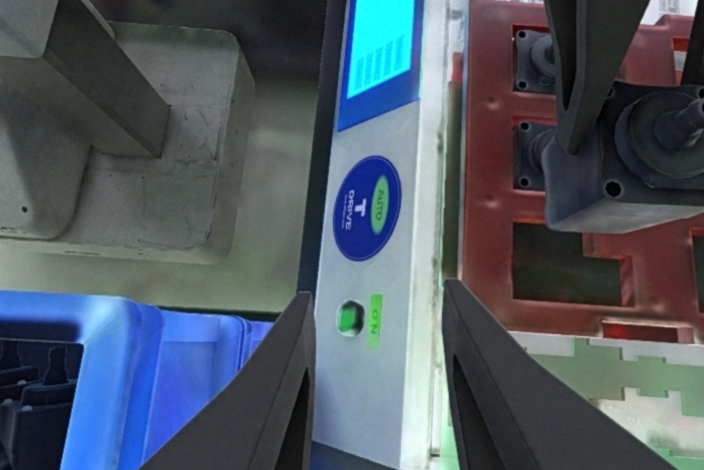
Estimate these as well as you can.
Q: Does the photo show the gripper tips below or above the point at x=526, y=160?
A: below
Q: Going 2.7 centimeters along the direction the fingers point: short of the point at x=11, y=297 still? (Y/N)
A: Y
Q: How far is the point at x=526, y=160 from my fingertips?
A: approx. 21.6 centimeters
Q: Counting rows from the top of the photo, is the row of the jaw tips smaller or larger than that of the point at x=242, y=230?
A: larger
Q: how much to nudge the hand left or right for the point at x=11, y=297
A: 12.4 centimeters to the left
